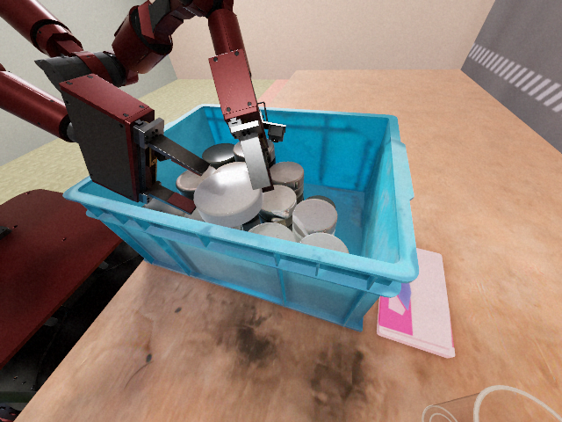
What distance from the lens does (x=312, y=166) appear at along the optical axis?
628 millimetres

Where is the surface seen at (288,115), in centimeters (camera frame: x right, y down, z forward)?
(2.0, -25.9, 53.8)

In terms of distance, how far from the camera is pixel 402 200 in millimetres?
283

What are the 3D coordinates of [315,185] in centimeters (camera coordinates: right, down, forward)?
(11.8, -8.8, 67.4)

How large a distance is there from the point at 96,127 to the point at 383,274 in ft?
1.206

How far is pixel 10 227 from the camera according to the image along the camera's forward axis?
26.27 inches

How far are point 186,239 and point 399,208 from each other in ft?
1.053

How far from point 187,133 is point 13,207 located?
2.563ft

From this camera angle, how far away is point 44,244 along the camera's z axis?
1.992 feet

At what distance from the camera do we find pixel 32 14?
36.9 cm

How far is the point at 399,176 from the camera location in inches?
12.56

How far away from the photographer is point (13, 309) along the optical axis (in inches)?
18.78

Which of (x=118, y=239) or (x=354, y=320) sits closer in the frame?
(x=354, y=320)

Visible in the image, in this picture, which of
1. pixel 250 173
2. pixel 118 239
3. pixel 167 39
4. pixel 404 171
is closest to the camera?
pixel 250 173

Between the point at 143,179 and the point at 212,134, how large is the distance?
41.2 centimetres

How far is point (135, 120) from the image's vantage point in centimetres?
22.5

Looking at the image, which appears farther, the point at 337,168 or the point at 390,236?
the point at 337,168

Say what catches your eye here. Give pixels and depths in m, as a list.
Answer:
- round cap (306, 217): 0.416 m
